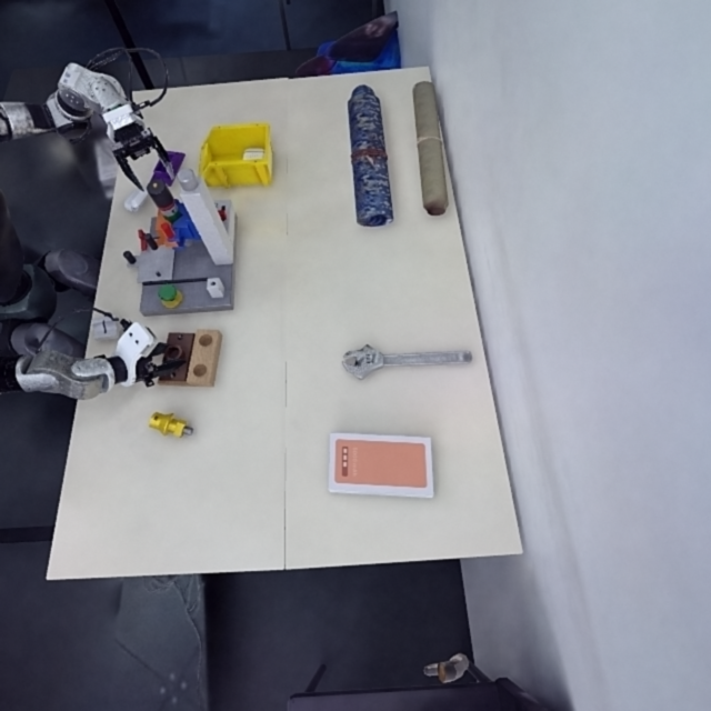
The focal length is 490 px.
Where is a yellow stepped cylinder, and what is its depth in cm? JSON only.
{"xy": [179, 428], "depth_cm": 90.5}
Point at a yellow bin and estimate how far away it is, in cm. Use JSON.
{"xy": [232, 143], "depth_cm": 117.8}
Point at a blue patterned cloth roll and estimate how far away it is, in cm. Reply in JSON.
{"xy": [367, 134], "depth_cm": 116.8}
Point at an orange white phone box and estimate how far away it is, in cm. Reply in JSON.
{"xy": [401, 477], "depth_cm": 85.4}
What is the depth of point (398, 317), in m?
1.02
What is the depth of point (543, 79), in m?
0.62
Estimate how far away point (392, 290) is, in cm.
104.2
